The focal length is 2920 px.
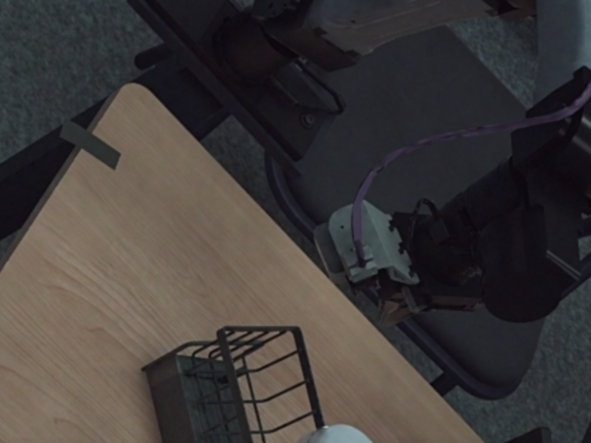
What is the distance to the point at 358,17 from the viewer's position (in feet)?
8.073

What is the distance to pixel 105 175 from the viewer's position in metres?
2.493

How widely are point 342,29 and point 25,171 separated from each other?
1.476ft

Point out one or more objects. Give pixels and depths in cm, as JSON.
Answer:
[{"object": "dark green wire basket", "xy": [213, 396], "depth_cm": 244.4}]

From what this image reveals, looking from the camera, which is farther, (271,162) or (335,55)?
(271,162)

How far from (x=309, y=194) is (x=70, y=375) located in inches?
23.72

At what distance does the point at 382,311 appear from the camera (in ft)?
7.526

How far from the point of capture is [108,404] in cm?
239.6

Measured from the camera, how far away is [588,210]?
2.171 metres

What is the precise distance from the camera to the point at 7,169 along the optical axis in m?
2.835

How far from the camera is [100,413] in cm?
238.6

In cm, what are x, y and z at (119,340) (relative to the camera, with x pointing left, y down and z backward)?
(14.7, 10.0, -243.2)

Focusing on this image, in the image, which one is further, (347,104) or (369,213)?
(347,104)

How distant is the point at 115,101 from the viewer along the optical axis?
2536 mm

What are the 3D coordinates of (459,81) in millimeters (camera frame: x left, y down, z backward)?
(-177, -151, -3152)

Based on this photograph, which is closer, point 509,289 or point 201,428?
point 509,289

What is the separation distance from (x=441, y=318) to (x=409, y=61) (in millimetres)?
294

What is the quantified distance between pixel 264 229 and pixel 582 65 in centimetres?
52.8
